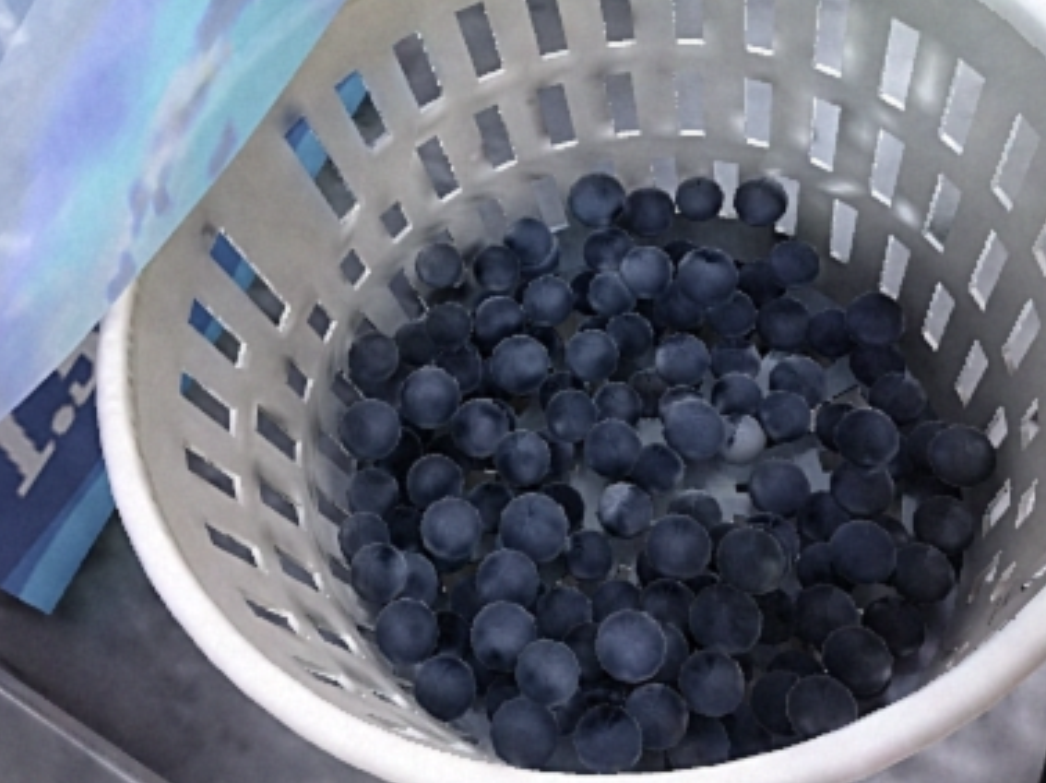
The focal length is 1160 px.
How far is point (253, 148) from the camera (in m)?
0.247
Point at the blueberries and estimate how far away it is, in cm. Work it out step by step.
Location: (731, 623)
Edges: (354, 477), (973, 534)
Span in pixels = √((973 − 354)² + (534 − 477)²) = 622 px
Real span ≈ 14.0 cm
Distance from the camera = focal length × real span ÷ span in pixels = 1160 × 14.0 ÷ 622 = 26.1 cm
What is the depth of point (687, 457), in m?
0.280
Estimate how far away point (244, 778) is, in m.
0.282
